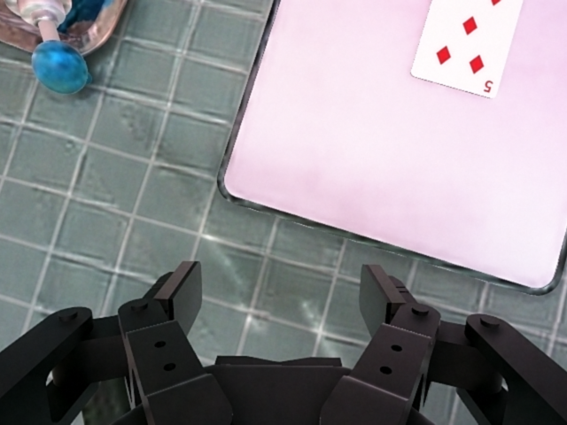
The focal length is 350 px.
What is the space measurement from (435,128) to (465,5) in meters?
0.085

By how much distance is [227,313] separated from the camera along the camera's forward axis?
0.228 metres

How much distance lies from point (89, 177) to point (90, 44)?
3.35 inches

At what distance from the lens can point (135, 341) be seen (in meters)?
0.081

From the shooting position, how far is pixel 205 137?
236 mm

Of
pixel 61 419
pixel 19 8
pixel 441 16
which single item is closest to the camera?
pixel 61 419

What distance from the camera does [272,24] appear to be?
0.234 metres

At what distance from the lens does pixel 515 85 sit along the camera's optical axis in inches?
8.89

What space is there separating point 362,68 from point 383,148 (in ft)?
0.181

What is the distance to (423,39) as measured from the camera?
0.750 ft

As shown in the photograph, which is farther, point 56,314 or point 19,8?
point 19,8

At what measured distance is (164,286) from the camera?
0.123m

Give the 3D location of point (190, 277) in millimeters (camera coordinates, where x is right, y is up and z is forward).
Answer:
(-36, -25, 135)

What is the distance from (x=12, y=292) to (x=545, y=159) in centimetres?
36.0

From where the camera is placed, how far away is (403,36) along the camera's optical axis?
0.231 metres

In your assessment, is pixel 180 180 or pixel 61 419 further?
pixel 180 180

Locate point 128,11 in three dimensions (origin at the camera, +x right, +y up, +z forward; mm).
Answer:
(-109, 140, 244)

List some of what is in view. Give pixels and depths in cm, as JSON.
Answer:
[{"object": "playing card", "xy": [457, 31], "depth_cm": 22.8}, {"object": "blue detergent bottle", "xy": [56, 57], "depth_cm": 20.0}, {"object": "whiteboard", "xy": [312, 92], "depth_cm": 23.1}]
